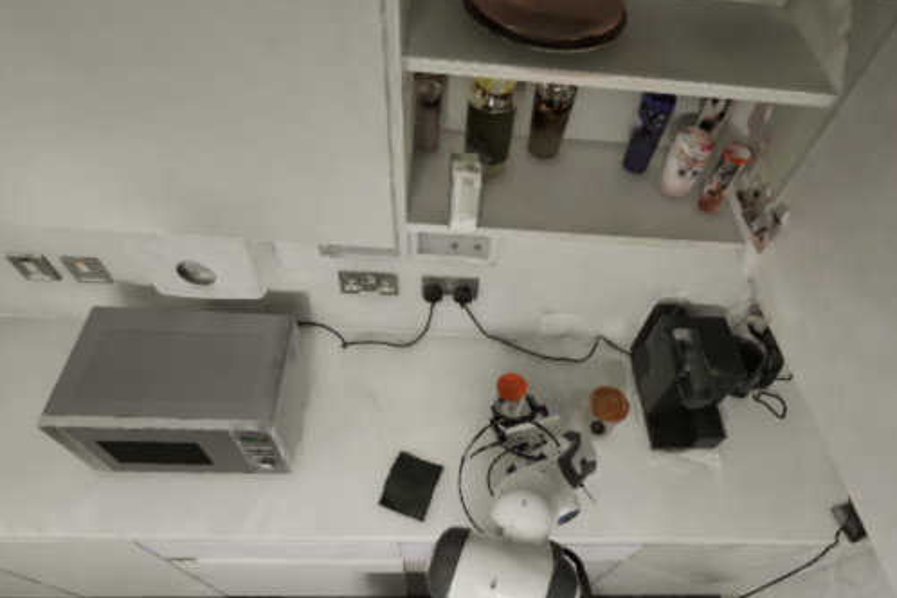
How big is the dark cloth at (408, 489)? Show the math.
Actual size ≈ 13.8 cm
Edge pixels: (400, 513), (420, 459)
Size in the image = √((420 − 400)² + (513 − 459)²) = 58 px
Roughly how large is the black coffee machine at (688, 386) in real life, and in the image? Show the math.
Actual size ≈ 34.9 cm
Edge pixels: (688, 317), (688, 450)
Size in the image = 450 − 317 = 133 px
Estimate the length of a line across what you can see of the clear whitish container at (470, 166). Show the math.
Actual size ≈ 15.1 cm
Edge pixels: (470, 131), (470, 231)
Size in the image = 231 − 131 = 100 px
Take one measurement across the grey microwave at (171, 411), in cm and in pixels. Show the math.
Actual size ≈ 36.6 cm
Edge pixels: (169, 471), (177, 310)
Size in the image = √((177 − 169)² + (471 − 310)²) = 161 px
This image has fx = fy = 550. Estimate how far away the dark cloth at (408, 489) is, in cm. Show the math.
Distance from the camera = focal length × actual size / size in the image = 550 × 13.8 / 58 = 130.9 cm
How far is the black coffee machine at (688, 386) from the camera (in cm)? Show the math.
Distance from the camera = focal length × actual size / size in the image = 550 × 34.9 / 133 = 144.3 cm
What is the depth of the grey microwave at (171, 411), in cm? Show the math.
Distance from the camera = focal length × actual size / size in the image = 550 × 36.6 / 161 = 125.0 cm
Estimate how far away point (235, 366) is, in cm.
116.2
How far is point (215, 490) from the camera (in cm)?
126.8
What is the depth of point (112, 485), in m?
1.25
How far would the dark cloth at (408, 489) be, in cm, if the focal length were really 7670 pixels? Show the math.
Distance from the camera = focal length × actual size / size in the image = 7670 × 13.8 / 58 = 1824.9 cm
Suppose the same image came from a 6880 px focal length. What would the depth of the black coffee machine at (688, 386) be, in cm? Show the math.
Distance from the camera = focal length × actual size / size in the image = 6880 × 34.9 / 133 = 1805.4 cm
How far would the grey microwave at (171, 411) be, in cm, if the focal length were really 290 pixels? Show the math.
Distance from the camera = focal length × actual size / size in the image = 290 × 36.6 / 161 = 65.9 cm
